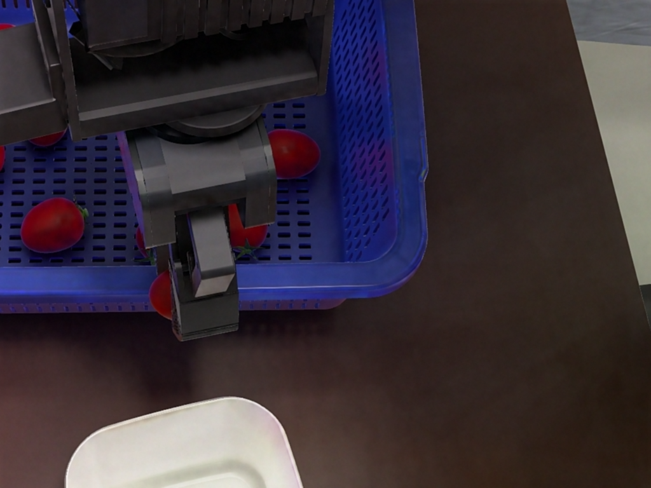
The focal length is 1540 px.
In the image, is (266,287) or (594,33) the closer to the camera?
(266,287)

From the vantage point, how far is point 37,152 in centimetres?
91.8

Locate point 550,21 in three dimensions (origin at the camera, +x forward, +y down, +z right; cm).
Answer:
(100.0, -14.5, 14.6)

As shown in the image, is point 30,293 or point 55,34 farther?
point 30,293

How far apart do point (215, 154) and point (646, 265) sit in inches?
48.92

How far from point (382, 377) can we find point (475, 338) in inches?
2.39

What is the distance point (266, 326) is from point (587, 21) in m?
0.769

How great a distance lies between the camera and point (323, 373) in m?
0.880

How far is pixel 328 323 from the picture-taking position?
89.4cm

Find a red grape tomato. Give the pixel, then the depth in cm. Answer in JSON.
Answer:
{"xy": [49, 215], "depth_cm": 86.9}

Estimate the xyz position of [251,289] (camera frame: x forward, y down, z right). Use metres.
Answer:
(0.773, 0.023, -0.037)

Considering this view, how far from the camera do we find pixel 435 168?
94.5 cm

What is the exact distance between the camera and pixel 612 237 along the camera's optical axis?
932mm

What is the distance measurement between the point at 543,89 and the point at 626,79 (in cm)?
92.9

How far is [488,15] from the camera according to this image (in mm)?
998

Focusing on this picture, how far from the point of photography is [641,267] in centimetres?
175.9

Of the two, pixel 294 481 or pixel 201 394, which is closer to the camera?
pixel 294 481

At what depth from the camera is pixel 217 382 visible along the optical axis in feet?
2.864
